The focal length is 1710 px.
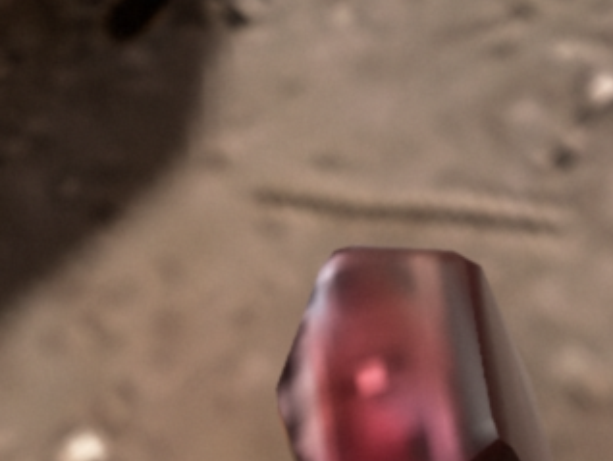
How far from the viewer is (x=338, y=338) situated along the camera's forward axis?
0.229 m

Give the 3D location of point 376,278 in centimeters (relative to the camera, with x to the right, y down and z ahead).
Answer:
(1.0, 0.7, 23.3)

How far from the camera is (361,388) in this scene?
224 millimetres

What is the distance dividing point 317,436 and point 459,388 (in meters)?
0.020

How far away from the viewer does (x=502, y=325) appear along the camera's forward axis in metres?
0.240

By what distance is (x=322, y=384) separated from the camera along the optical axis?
8.92 inches

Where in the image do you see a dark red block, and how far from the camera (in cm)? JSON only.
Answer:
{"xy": [438, 415], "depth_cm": 21.8}

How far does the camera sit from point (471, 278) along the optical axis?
233 mm

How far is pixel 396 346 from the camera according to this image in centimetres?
22.6

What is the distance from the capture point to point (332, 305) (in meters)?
0.233

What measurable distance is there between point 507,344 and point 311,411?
32 millimetres

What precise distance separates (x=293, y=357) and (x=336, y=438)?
1.6cm

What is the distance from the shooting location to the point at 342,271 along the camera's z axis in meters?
0.235

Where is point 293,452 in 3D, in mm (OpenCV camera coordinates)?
(-2, 29, 226)
